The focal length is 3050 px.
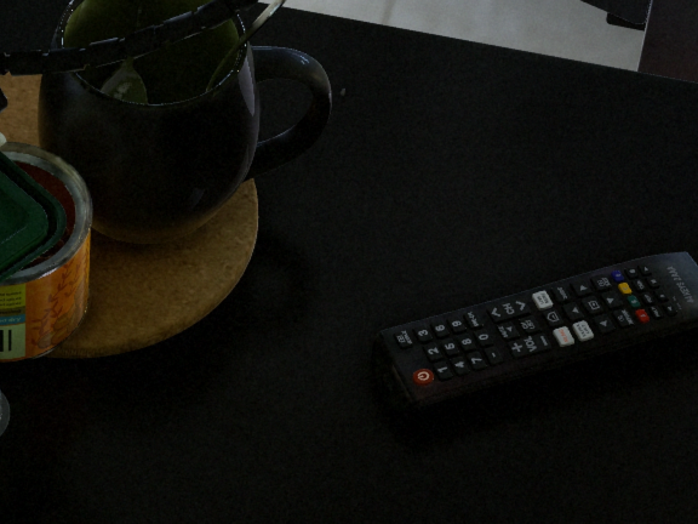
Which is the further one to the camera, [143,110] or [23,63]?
[143,110]

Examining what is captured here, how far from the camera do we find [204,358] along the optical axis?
1.448m

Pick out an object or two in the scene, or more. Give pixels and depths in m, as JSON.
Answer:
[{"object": "black remote", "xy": [496, 357], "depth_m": 1.432}]

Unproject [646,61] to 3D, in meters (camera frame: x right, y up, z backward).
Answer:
(0.178, 0.120, -1.830)

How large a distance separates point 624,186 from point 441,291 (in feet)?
0.394

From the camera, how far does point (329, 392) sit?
144.1 centimetres

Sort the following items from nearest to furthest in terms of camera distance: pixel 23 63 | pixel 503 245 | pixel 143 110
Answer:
pixel 23 63 → pixel 143 110 → pixel 503 245

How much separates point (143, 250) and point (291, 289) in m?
0.074

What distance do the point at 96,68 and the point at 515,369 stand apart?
10.03 inches

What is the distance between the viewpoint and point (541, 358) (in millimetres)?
1436

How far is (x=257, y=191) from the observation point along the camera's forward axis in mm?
1518

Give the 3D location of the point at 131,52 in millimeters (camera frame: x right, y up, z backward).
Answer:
(-88, 85, -1241)

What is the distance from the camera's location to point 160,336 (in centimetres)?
144.7

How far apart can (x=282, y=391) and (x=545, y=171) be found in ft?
0.646

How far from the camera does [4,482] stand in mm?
1394

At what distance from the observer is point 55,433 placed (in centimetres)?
141.3

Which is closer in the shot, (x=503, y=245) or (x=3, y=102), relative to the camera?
(x=3, y=102)

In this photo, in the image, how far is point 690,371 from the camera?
146.5 cm
